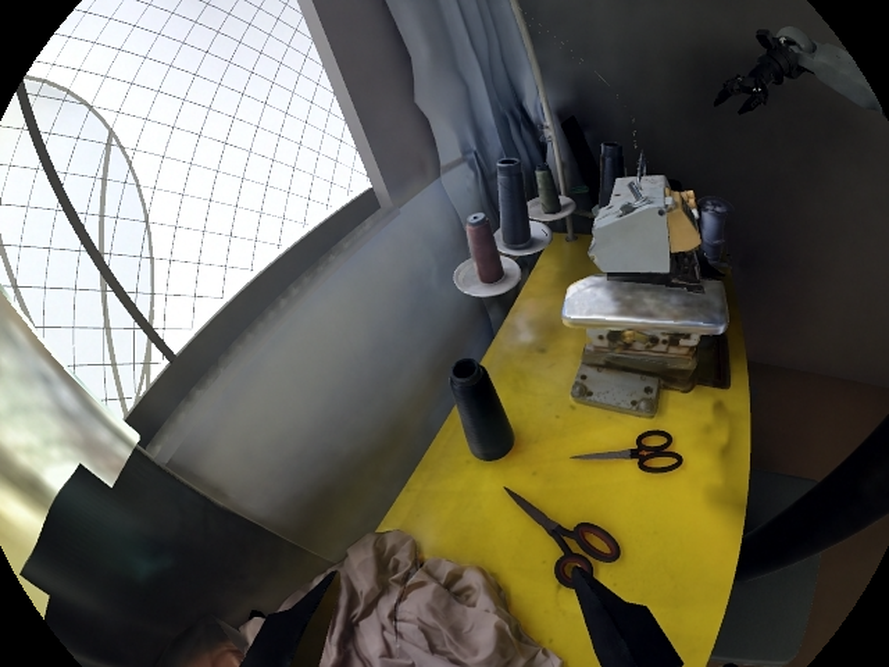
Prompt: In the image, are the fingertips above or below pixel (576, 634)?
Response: Above

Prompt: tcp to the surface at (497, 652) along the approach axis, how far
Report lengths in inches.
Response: 4.7 in

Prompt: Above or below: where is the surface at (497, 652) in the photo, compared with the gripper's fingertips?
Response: Below

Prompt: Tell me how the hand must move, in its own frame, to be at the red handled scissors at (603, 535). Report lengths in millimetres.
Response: Right: 193 mm / down: 178 mm / forward: 219 mm

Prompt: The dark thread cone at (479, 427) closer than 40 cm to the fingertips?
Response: Yes

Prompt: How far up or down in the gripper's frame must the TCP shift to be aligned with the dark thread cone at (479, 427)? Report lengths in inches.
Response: Down: 2.2 in

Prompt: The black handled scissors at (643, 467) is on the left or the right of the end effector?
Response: Right

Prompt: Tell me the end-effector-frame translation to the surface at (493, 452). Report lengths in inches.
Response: Right: 2.6 in / down: 4.2 in / forward: 13.7 in

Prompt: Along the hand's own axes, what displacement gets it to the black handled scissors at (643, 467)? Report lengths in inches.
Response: Right: 10.6 in / down: 4.5 in / forward: 10.6 in

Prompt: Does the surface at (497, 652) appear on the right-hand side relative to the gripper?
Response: Yes

